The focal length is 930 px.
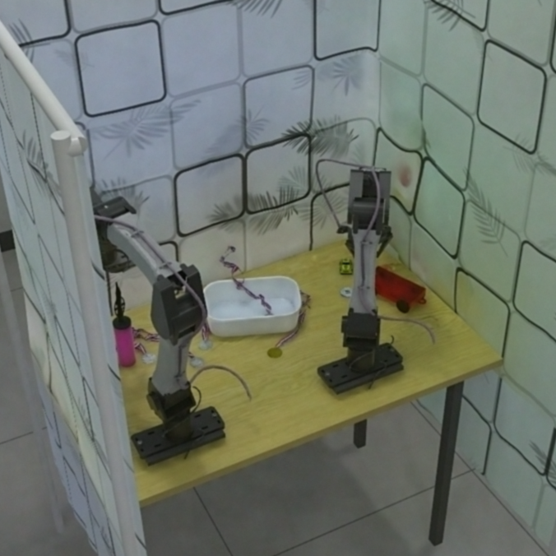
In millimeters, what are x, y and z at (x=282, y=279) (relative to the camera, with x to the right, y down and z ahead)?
(11, 3, 2424)

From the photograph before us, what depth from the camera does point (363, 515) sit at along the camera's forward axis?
2830 millimetres

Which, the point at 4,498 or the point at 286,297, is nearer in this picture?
the point at 286,297

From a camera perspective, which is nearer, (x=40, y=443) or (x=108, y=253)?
(x=108, y=253)

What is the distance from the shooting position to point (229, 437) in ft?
6.793

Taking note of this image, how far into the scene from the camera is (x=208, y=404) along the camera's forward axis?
2.152m

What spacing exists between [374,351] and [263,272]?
512 millimetres

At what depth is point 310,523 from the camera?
2.808 m

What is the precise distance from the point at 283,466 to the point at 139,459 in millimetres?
1032

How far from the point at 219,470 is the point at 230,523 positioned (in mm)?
872

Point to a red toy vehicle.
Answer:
(412,294)

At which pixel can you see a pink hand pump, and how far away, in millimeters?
(127,358), 2234 millimeters

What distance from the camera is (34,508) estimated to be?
2858 mm

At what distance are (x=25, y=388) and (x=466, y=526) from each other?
1.340 metres

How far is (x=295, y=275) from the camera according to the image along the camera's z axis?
8.325 ft

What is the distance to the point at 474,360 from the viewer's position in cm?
225.8

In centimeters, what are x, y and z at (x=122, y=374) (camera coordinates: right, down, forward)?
(-37.4, 23.1, 223.3)

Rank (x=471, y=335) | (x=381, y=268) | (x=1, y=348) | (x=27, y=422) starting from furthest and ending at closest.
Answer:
(x=1, y=348), (x=27, y=422), (x=381, y=268), (x=471, y=335)

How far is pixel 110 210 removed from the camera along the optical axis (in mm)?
1826
